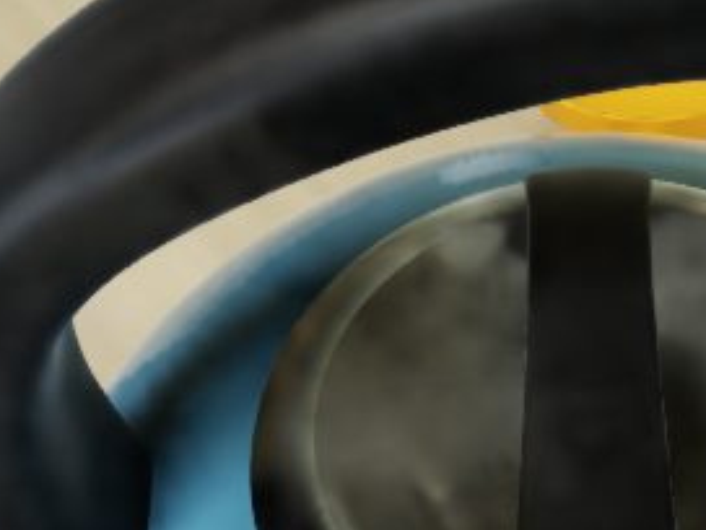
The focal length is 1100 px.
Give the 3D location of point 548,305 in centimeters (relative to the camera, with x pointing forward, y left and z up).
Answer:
(13.6, -2.5, -0.5)

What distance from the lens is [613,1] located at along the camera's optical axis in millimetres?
84

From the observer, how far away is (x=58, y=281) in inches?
4.10

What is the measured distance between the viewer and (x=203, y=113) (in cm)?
9.1

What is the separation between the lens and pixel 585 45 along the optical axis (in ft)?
0.283

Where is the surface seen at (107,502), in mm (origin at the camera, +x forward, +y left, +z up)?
(149, 30, -30)

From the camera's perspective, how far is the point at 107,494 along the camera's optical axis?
0.149 metres

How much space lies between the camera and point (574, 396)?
0.418 ft

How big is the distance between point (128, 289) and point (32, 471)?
208 millimetres

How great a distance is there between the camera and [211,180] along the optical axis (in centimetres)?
9.5

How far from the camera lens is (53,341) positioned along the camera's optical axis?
0.372ft

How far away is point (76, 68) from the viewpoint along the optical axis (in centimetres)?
10.0

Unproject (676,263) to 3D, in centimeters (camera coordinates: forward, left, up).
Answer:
(16.8, -5.1, 0.0)
